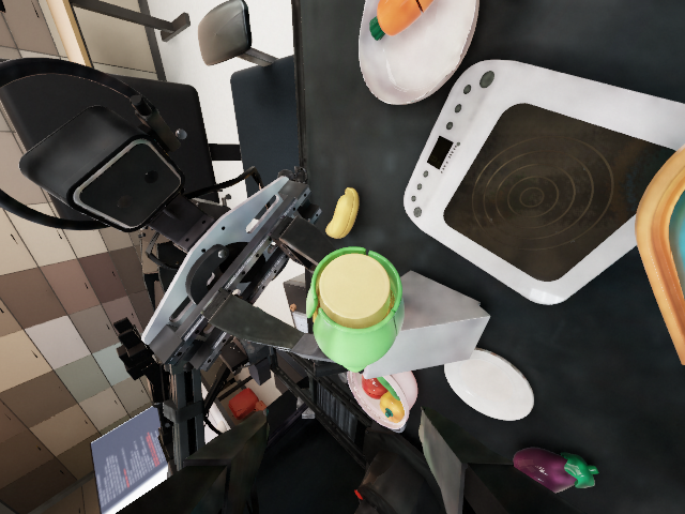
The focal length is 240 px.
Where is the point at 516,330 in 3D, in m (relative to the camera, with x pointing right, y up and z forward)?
(0.196, -0.081, 0.265)

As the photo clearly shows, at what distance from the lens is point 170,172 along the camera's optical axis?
0.140 m

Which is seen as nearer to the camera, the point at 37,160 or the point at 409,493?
the point at 37,160

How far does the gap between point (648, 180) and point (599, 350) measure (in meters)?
0.160

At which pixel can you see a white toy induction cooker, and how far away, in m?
[577, 174], 0.172 m

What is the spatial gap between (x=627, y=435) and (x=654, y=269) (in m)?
0.248

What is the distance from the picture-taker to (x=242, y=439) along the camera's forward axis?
74 millimetres

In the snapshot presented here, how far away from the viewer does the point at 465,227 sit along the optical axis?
0.236 meters

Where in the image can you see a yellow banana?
[343,228]

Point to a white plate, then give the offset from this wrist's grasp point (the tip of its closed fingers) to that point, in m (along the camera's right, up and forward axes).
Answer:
(505,389), offset (0.200, -0.102, 0.201)

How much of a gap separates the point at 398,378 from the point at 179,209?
1.181ft

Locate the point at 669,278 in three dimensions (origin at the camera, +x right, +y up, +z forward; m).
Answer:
(0.144, -0.009, 0.103)

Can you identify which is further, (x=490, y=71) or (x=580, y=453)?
(x=580, y=453)

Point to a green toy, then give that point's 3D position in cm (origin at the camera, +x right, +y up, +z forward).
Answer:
(343, 350), at (0.1, -3.5, 9.0)

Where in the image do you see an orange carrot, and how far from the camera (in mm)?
[395,20], 224 mm

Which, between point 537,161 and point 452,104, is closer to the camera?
point 537,161

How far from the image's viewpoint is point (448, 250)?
11.37 inches

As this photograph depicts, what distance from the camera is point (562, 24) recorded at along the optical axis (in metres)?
0.176

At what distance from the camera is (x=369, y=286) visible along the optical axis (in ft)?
0.275

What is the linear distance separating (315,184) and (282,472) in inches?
27.03

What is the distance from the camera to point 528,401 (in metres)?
0.271

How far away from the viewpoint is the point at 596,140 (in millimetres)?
160
